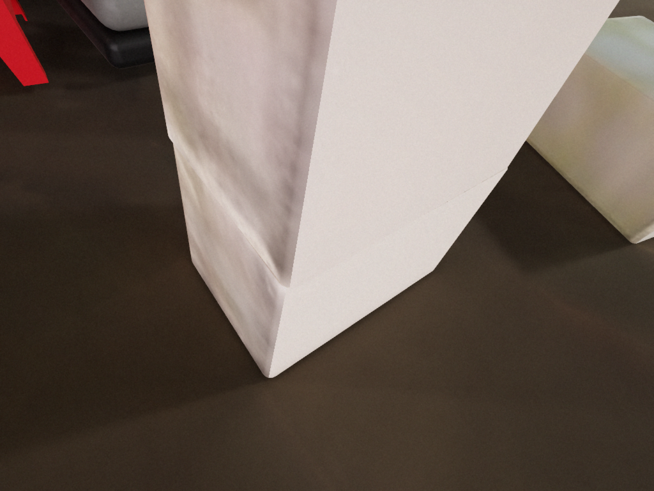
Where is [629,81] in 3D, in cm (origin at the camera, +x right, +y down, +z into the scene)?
(58.7, -31.8, 75.4)

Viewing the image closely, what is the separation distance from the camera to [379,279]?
1.601 ft

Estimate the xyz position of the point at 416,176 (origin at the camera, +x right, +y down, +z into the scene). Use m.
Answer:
(0.075, -0.057, 0.325)

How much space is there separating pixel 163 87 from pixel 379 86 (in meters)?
0.245

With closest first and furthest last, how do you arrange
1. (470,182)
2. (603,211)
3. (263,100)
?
1. (263,100)
2. (470,182)
3. (603,211)

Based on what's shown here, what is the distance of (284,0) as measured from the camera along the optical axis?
0.589ft

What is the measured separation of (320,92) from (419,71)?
0.230ft

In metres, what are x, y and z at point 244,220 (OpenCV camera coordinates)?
(-0.072, -0.021, 0.338)

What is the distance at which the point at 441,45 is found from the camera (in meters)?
0.220

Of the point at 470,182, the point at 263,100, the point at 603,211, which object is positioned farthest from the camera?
the point at 603,211

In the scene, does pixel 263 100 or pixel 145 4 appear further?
pixel 145 4

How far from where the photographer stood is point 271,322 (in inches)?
15.47

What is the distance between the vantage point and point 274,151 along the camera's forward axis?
0.803 ft

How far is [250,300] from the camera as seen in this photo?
422 millimetres

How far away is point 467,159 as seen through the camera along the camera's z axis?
14.76 inches

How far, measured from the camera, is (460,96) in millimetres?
277

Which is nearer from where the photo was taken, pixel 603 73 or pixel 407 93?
pixel 407 93

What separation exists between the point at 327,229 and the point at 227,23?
0.476 ft

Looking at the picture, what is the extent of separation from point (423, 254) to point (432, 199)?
162 mm

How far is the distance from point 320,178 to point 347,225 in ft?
0.252

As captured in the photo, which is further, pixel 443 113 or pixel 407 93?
pixel 443 113

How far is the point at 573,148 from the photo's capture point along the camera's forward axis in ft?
2.841

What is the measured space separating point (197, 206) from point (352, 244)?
8.15 inches
